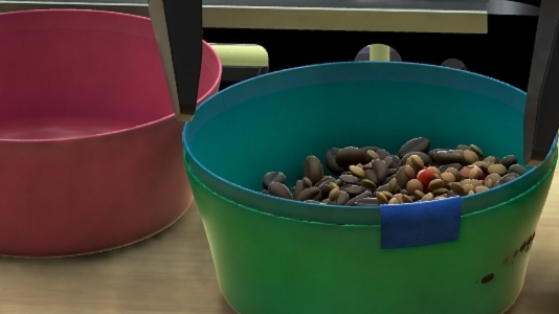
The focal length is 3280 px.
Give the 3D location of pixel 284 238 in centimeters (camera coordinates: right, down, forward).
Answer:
(0.1, 2.5, 99.5)

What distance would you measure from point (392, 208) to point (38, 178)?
13.6 cm

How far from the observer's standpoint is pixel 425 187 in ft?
3.480

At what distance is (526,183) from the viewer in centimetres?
100.4

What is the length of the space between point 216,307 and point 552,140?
0.785ft

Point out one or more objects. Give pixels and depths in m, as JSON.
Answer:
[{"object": "pink bowl", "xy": [65, 128], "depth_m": 1.165}]

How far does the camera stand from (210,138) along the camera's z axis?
3.482 ft

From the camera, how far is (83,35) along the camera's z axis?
115.9cm

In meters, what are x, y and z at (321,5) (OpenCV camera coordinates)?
(0.015, -0.054, 1.179)

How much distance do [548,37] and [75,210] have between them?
26.9 centimetres

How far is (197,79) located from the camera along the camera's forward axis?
2.689 feet

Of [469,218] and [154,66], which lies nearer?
[469,218]

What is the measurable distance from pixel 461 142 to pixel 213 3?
0.457 feet

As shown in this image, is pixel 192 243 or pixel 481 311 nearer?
pixel 481 311

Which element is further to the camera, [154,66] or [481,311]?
[154,66]

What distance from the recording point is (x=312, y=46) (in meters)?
1.176

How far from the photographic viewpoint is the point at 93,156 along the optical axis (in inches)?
41.64

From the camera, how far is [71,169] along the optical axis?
1.058m
